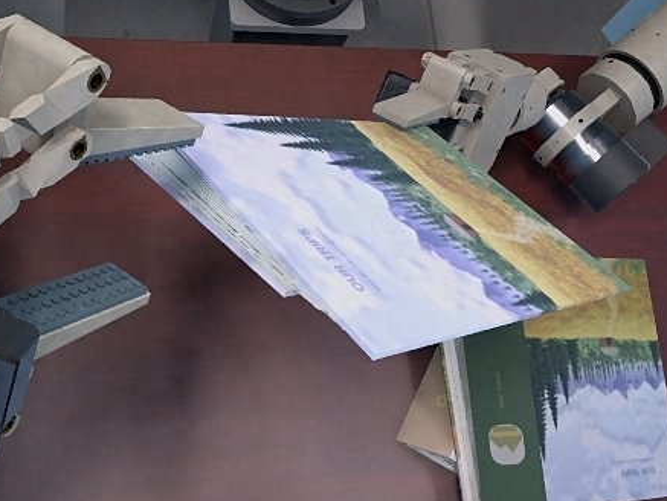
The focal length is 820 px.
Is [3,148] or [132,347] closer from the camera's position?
[3,148]

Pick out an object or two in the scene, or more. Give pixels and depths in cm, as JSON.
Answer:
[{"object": "photo album", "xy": [415, 277], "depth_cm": 30.6}]

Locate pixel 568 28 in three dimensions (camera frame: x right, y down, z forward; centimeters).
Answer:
(50.5, -47.9, 180.8)

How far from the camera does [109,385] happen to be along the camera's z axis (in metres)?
0.621

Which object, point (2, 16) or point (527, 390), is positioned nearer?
point (527, 390)

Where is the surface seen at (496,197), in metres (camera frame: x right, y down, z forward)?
(0.080, -0.026, 0.414)

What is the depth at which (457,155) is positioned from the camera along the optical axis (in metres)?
0.441

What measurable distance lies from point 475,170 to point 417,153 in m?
0.037

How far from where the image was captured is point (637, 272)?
68.8 cm

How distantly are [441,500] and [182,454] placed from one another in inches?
8.16

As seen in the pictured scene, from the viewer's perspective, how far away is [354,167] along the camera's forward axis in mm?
366

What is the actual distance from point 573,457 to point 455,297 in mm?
359

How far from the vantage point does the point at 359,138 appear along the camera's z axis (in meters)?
0.399

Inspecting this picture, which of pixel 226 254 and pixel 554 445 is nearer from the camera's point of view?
pixel 554 445

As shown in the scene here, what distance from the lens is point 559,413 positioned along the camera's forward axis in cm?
61.7

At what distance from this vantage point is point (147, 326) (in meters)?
0.642

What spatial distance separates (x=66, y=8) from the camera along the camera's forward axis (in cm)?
119.6

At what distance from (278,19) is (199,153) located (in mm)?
518
